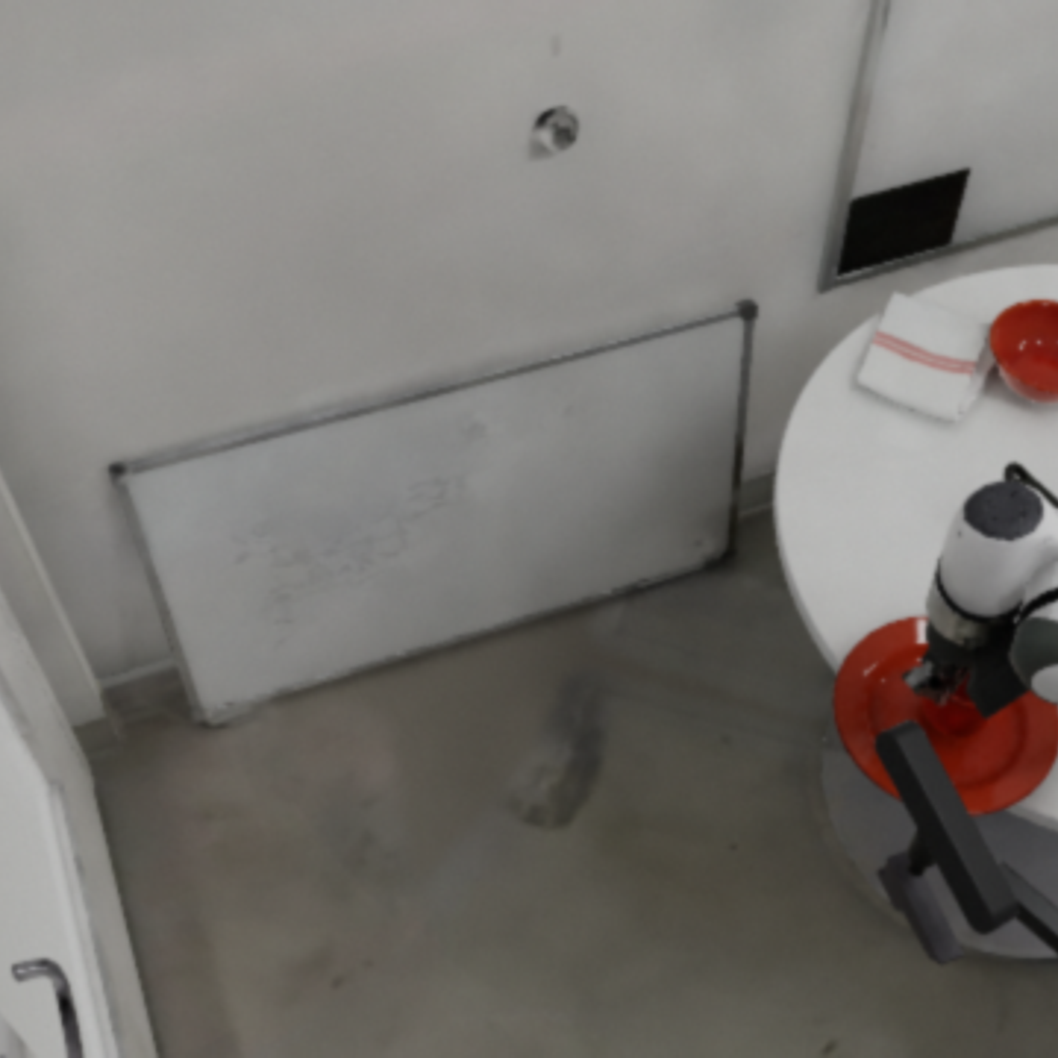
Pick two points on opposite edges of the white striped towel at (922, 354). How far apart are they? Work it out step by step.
Actual size ≈ 15.7 cm
Opposite edges: (875, 335), (983, 380)
Size in pixels = √((983 − 875)² + (380 − 335)²) = 117 px
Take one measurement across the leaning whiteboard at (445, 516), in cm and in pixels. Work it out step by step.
Actual size ≈ 97.5 cm
Opposite edges: (152, 593), (743, 440)
Size in pixels = √((743 − 152)² + (593 − 440)²) = 610 px
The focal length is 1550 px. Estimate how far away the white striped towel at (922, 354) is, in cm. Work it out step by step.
Depth = focal length × actual size ÷ size in pixels = 1550 × 15.7 ÷ 117 = 208.0 cm
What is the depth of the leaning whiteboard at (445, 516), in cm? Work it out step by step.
Depth = focal length × actual size ÷ size in pixels = 1550 × 97.5 ÷ 610 = 247.7 cm
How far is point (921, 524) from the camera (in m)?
1.95
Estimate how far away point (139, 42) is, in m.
1.68
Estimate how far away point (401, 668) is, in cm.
265.9
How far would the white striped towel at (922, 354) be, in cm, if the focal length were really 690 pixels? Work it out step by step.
Depth = focal length × actual size ÷ size in pixels = 690 × 15.7 ÷ 117 = 92.6 cm
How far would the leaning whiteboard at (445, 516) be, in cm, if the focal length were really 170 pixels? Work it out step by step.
Depth = focal length × actual size ÷ size in pixels = 170 × 97.5 ÷ 610 = 27.2 cm
